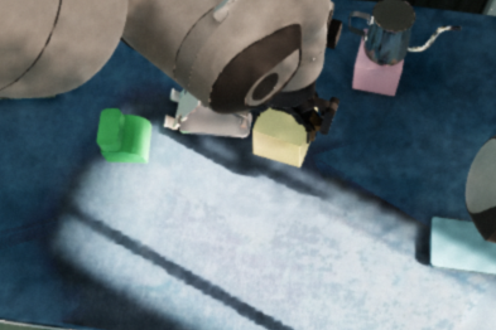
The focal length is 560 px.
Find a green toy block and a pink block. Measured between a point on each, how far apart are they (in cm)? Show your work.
Green toy block: pixel (115, 132), depth ≈ 82.3 cm
Pink block: pixel (384, 77), depth ≈ 89.1 cm
Difference across the image ≈ 41.2 cm
Depth difference = 89.1 - 82.3 = 6.8 cm
Distance = sqrt(difference across the image^2 + depth difference^2) = sqrt(41.2^2 + 6.8^2) = 41.8 cm
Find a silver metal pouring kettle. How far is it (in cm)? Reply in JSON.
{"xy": [389, 28], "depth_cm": 81.3}
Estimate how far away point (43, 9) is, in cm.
26.1
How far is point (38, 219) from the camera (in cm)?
81.9
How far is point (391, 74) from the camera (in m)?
0.882
